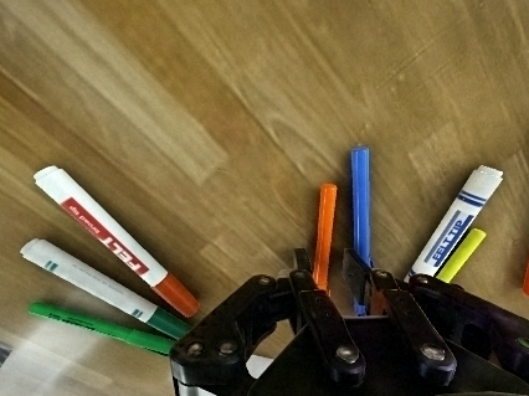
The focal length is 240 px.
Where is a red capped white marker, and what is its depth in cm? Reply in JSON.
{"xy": [85, 212], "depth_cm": 14.4}
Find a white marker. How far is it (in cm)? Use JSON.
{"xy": [452, 232], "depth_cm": 15.5}
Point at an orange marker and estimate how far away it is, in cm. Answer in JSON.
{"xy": [321, 277], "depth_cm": 17.4}
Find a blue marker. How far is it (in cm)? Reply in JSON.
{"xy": [361, 247], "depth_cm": 16.2}
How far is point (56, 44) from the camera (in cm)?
11.7
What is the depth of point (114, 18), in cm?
11.3
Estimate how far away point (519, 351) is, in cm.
7.8
